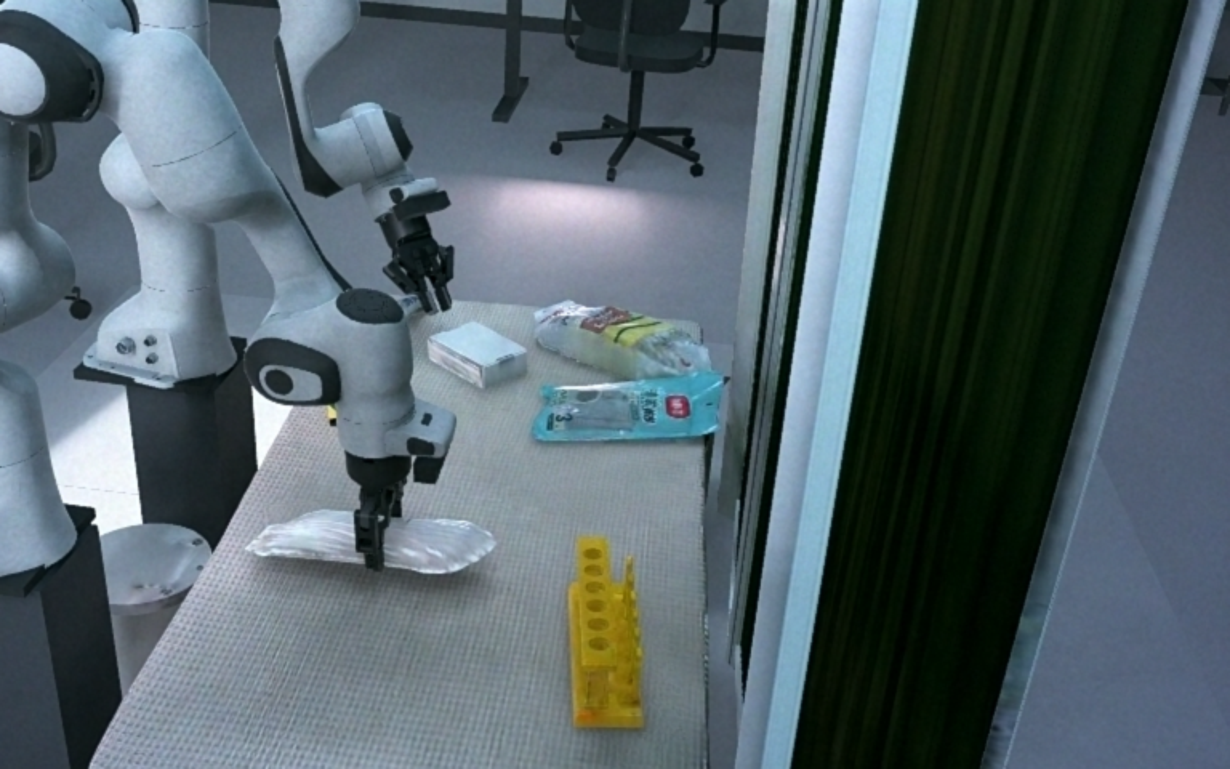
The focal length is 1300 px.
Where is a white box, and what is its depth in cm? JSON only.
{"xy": [455, 346], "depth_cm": 204.5}
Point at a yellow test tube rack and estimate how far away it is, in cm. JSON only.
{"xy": [606, 676], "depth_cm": 136.0}
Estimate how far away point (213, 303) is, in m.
1.95
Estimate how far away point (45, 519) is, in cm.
153.0
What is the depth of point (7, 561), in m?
1.51
